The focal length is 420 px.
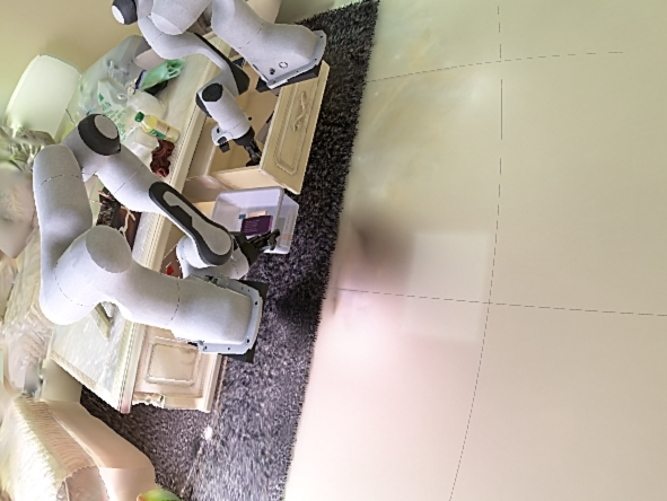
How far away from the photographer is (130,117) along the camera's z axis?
1324mm

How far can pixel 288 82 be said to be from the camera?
1.035 m

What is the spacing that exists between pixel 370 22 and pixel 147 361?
1560mm

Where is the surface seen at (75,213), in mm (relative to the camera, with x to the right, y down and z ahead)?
(-470, -68, 660)

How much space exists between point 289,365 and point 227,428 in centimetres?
35.9

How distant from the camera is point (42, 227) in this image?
0.636m

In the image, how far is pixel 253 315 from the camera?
84.3 cm

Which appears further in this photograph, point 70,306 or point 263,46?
point 263,46

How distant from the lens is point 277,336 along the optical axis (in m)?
1.366

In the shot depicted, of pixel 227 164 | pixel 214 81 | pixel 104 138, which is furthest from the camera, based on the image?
pixel 227 164

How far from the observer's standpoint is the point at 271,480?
120.7cm

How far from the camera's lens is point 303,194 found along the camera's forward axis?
1.495 meters

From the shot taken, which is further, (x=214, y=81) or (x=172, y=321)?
(x=214, y=81)

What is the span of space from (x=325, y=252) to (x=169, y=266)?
2.065 ft

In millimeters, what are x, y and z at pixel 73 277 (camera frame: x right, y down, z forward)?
(-423, 43, 591)

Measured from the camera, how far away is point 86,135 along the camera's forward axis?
2.424ft

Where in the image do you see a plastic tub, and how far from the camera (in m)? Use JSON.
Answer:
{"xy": [278, 208], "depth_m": 1.267}

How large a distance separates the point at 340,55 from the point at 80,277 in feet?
4.588
